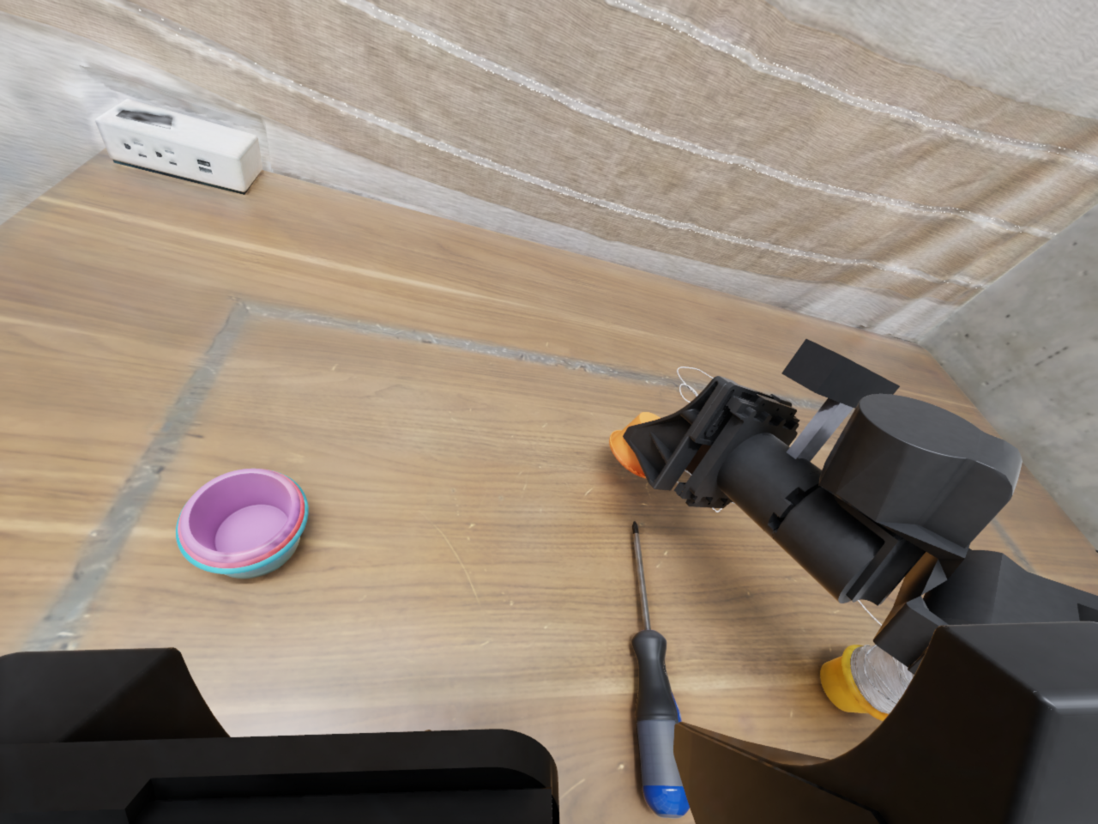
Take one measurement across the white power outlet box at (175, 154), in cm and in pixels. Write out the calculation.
Real size ≈ 8.1 cm
Edges: (169, 176), (186, 115)
Size in the image = √((186 - 169)² + (176 - 115)²) = 63 px
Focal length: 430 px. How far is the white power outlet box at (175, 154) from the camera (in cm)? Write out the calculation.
Distance from the camera = focal length · real size / size in the image = 430 · 8.1 / 63 = 55.3 cm
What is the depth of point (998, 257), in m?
0.800
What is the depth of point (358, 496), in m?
0.368
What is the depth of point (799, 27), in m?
0.514
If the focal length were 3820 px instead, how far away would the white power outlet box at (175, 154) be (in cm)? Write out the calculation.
Distance from the camera = focal length · real size / size in the image = 3820 · 8.1 / 63 = 491.1 cm
